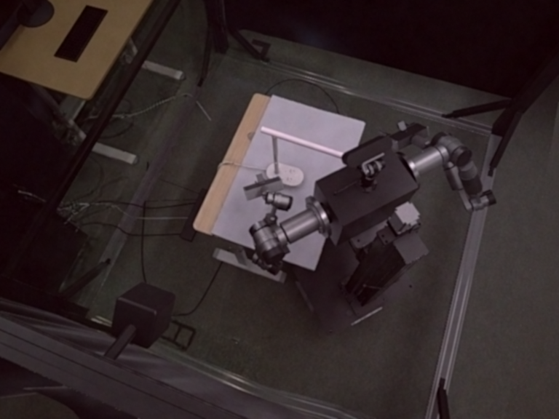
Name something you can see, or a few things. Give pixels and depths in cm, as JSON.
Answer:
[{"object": "white desk lamp", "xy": [292, 180], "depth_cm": 198.6}]

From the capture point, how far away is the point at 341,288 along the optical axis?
6.837 ft

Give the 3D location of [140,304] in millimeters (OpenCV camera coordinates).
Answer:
(-199, 136, 610)

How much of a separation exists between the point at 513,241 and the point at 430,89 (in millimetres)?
1154

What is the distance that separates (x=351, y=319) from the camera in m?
2.08

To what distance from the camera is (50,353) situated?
0.50 m

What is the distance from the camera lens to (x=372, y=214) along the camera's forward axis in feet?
4.58

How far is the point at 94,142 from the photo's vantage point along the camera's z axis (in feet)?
6.64

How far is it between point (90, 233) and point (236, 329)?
1087 millimetres

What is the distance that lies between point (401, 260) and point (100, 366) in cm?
103.8

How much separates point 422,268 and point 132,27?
2094 millimetres

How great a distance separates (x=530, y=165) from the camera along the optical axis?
2717mm

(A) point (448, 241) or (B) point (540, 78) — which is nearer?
(B) point (540, 78)

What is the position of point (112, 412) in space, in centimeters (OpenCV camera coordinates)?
(-23.6, 28.7, 60.1)

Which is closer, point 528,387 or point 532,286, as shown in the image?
point 528,387

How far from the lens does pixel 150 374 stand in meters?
1.29

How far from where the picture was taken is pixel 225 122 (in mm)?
2892

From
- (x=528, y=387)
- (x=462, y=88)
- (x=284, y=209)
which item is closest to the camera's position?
(x=284, y=209)
